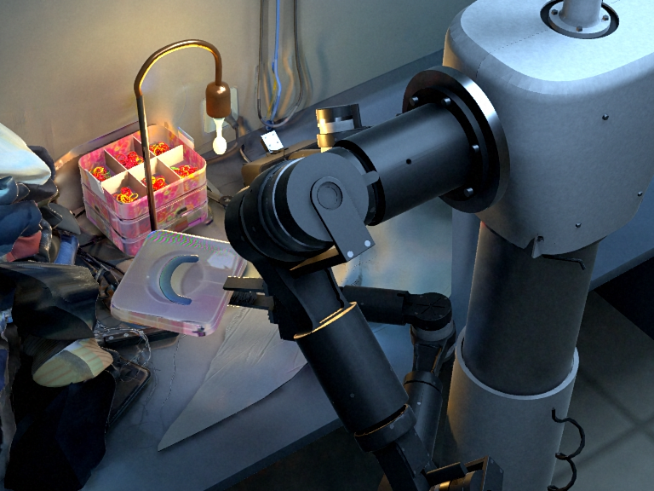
As far as I can tell, the black phone at x=125, y=395 is 194 centimetres from the camera.
The black phone at x=125, y=395 and the dark glossy cloth at x=37, y=309 are 21 centimetres apart.
Along the camera's viewing axis, the surface at x=131, y=164 is 222 centimetres out.
As far as I can tell, the copper desk lamp at x=220, y=101 is 198 centimetres from the camera.
The light grey cloth at x=232, y=385 has a depth from the camera of 196 centimetres.
Of the pair the dark glossy cloth at x=37, y=309 and the surface at x=444, y=95, the one farther out is the dark glossy cloth at x=37, y=309.
